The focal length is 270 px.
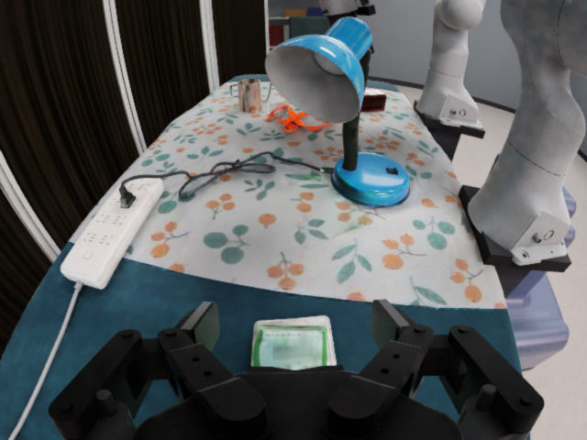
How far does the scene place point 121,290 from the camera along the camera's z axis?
0.311 meters

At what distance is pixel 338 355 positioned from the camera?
0.259m

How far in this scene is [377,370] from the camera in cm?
6.6

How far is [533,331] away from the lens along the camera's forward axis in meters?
0.536

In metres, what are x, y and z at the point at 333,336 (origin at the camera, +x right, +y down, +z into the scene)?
(0.044, 0.128, 0.275)

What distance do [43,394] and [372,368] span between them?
1.303 feet

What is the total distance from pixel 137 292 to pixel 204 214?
0.164m

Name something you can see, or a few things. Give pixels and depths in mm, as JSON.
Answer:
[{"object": "black power cord", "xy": [224, 171], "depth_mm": 475}, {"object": "silver metal pitcher", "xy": [249, 102], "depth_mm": 705}, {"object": "orange lanyard", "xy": [295, 116], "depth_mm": 670}, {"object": "blue desk lamp", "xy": [327, 92], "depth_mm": 323}, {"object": "white power strip", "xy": [97, 253], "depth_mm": 316}]

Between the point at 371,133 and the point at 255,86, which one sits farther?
the point at 255,86

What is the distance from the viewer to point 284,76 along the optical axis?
30.9 centimetres

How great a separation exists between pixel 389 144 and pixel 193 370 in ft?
2.036

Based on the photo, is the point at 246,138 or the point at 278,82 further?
the point at 246,138

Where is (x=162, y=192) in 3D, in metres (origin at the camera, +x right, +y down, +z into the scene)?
(-0.243, -0.050, 0.463)

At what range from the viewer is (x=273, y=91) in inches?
34.78

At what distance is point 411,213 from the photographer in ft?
1.368

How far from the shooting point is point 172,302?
303 millimetres

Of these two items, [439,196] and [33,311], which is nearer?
[33,311]

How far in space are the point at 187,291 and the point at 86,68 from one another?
736 mm
